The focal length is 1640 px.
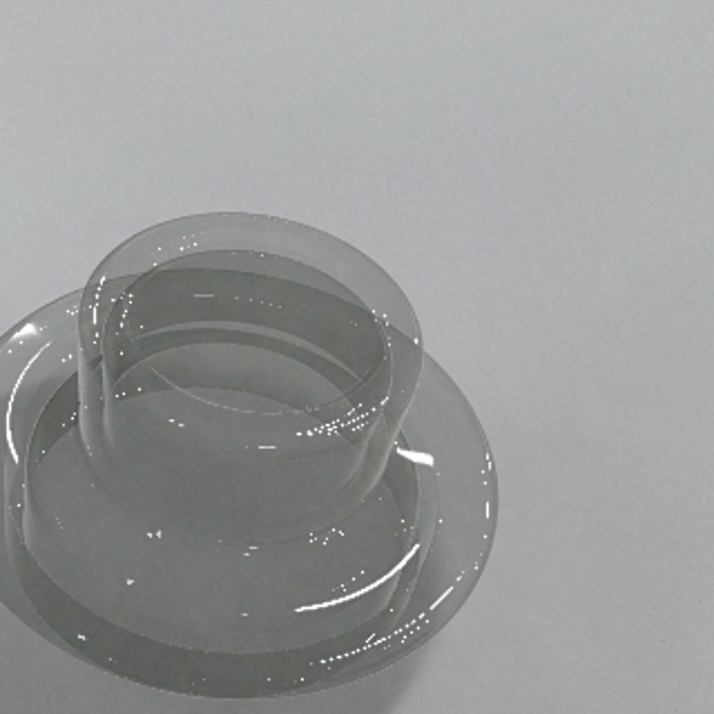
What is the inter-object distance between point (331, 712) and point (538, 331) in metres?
0.115

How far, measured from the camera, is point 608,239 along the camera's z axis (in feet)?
1.305

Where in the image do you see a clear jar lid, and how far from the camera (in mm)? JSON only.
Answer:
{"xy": [273, 402], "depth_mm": 262}

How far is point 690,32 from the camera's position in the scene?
0.477 m

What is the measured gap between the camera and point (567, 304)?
37.8 centimetres

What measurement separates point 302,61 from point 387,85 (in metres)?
0.023

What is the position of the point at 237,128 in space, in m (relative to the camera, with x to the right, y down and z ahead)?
(-0.029, -0.056, 0.404)

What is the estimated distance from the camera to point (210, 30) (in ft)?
1.420

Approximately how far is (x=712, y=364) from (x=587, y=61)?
0.395ft

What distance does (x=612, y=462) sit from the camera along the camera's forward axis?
13.50 inches

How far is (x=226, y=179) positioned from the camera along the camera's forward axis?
1.274 feet

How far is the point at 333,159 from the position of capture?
402 mm

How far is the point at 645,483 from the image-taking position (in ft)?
1.117

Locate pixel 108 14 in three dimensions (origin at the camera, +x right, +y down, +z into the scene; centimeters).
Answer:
(-6.5, -9.0, 42.9)
